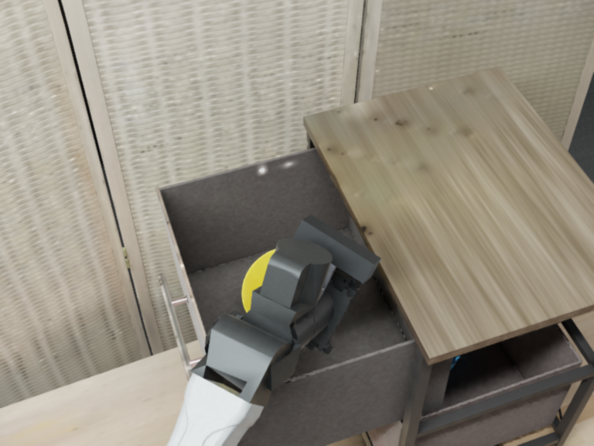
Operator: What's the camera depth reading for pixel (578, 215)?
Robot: 97.9 centimetres
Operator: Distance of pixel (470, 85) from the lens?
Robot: 113.5 centimetres
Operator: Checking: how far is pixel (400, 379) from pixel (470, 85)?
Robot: 43.9 centimetres
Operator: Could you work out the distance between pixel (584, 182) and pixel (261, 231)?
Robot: 45.6 centimetres
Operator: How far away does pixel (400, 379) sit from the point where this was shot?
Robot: 95.8 centimetres
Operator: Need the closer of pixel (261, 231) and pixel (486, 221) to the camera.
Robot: pixel (486, 221)
